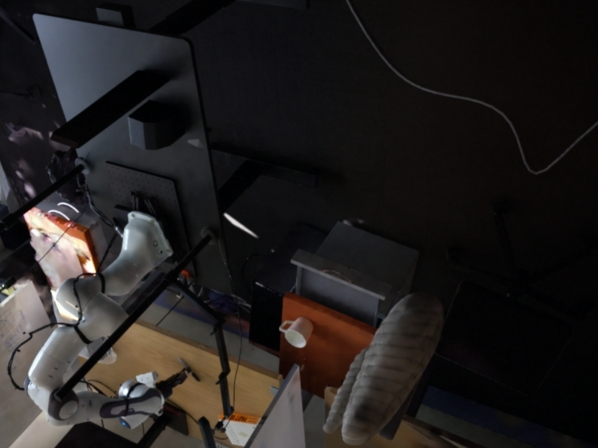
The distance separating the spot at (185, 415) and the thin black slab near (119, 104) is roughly 1.8 metres.
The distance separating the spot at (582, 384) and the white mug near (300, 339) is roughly 1.3 metres.
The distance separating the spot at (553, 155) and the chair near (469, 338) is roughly 0.7 metres.
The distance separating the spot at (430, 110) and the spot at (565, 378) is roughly 1.4 metres.
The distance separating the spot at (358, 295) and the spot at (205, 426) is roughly 0.7 metres.
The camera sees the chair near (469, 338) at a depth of 2.3 metres.
